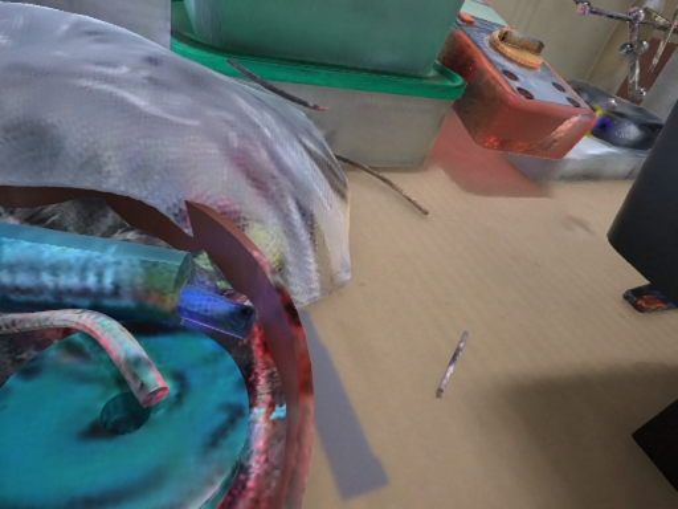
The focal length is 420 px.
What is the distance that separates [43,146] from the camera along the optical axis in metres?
0.11

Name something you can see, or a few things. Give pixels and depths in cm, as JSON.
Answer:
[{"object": "translucent plastic bag", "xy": [272, 174], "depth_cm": 13.6}, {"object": "magnifier stand", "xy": [616, 126], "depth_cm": 33.8}]

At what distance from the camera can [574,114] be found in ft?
0.85

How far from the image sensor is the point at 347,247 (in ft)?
0.64

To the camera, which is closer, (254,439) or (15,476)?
(15,476)

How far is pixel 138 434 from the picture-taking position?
0.07m

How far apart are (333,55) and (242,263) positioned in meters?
0.17

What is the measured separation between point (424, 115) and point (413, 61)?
33 mm

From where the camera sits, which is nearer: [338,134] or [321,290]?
[321,290]

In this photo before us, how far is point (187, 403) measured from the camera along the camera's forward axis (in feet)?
0.25

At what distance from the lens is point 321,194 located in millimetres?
158

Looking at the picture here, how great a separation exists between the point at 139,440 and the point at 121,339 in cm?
1.8

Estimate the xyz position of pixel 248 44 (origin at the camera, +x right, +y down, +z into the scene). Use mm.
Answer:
(-47, -108, 216)

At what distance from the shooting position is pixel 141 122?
114 millimetres

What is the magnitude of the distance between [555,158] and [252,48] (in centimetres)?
20.7

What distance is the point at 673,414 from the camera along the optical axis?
0.14m

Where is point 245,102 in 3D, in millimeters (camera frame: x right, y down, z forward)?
(-30, -49, 138)

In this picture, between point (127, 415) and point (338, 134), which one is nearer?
point (127, 415)
